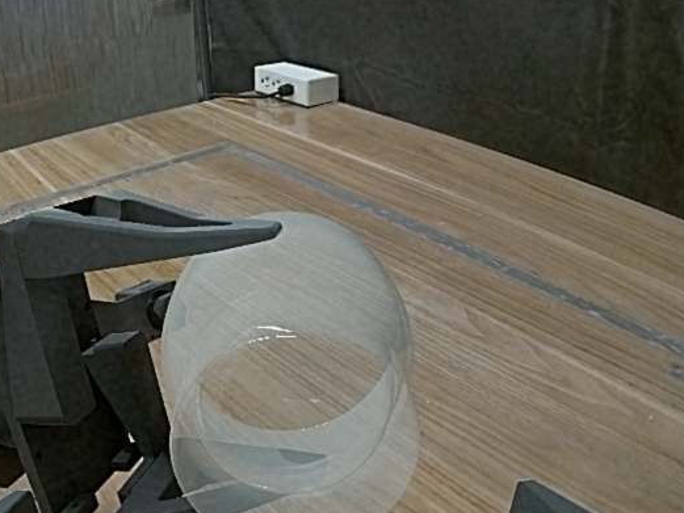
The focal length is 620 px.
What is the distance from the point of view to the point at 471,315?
49.1cm

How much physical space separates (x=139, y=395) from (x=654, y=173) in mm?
649

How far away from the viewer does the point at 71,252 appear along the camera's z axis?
17.4 cm

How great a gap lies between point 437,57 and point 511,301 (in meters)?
0.447

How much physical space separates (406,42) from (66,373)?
0.780 meters

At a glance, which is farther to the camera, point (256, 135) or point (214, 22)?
point (214, 22)

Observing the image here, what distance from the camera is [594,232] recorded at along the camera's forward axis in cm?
62.5

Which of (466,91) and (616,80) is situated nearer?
(616,80)

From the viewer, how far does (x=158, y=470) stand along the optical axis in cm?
22.7

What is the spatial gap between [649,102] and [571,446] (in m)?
0.450

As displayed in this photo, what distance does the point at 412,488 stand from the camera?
338 mm

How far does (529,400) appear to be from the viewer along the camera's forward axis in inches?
15.91

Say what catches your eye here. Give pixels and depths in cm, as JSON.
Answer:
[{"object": "clear cup", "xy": [273, 450], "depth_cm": 13.4}, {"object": "white power strip", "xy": [315, 82], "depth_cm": 96.4}]

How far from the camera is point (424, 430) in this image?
1.243 feet

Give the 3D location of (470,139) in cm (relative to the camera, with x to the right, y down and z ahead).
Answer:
(18.4, -16.3, 85.8)

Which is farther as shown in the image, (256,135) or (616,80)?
(256,135)

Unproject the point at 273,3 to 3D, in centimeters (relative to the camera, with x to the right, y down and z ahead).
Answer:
(-11.4, -45.2, 103.9)

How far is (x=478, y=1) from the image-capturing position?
0.745 meters
